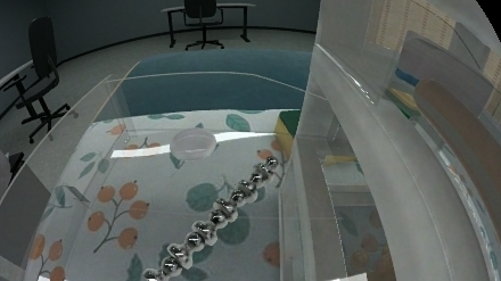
Query: Quick check: width of the whitish rounded disc? Answer in a sentence.
Result: The real width of the whitish rounded disc is roughly 2.6 centimetres.
Query: distance camera the whitish rounded disc
Answer in a sentence.
Result: In camera coordinates, the whitish rounded disc has a depth of 10.8 centimetres.
